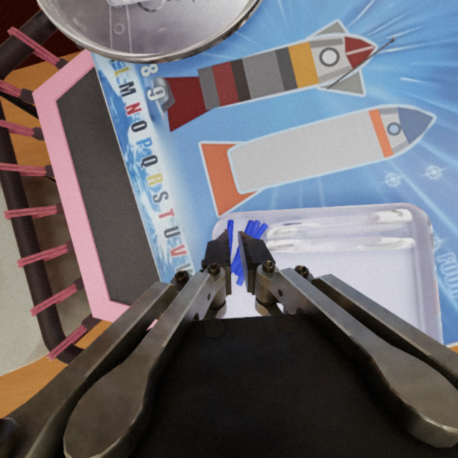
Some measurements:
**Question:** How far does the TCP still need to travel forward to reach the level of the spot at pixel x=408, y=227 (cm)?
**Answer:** 0.7 cm.

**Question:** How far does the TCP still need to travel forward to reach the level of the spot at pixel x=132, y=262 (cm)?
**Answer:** 20.3 cm.

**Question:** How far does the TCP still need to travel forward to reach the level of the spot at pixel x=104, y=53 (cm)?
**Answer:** 8.5 cm.

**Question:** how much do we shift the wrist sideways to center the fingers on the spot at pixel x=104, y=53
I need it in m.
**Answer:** Left 0.123 m.

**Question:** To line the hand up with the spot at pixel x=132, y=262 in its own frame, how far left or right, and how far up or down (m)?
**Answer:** Left 0.228 m, down 0.159 m.

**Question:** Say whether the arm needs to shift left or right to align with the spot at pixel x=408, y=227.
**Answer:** Right.

